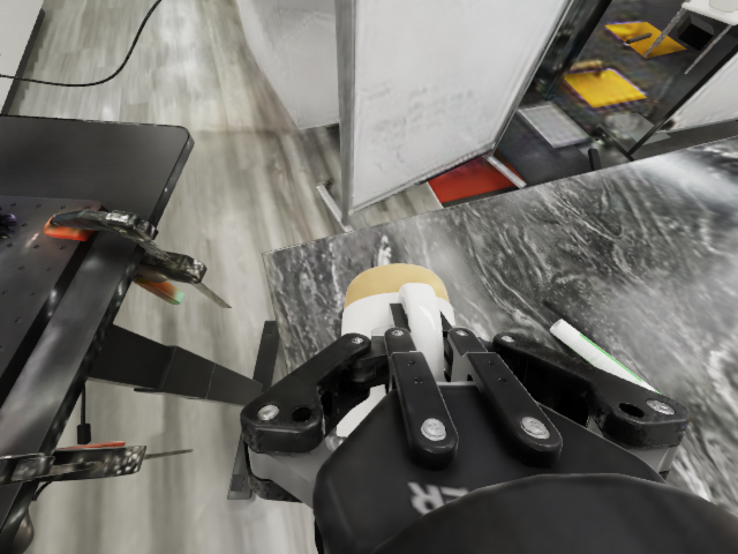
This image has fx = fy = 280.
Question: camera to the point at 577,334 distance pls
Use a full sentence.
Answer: By my estimate, the point at 577,334 is 27.5 cm from the camera.

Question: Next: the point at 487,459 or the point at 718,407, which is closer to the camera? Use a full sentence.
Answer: Between the point at 487,459 and the point at 718,407, the one that comes first in depth is the point at 487,459.

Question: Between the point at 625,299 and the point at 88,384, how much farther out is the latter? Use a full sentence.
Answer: Compared with the point at 625,299, the point at 88,384 is farther from the lens by 80.0 cm.

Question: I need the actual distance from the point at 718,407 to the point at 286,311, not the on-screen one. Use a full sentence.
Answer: The 3D distance between the point at 718,407 and the point at 286,311 comes to 42.8 cm.

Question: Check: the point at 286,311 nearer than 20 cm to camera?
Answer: No

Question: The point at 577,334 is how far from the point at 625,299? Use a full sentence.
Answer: distance from the point at 625,299 to the point at 577,334 is roughly 10.0 cm

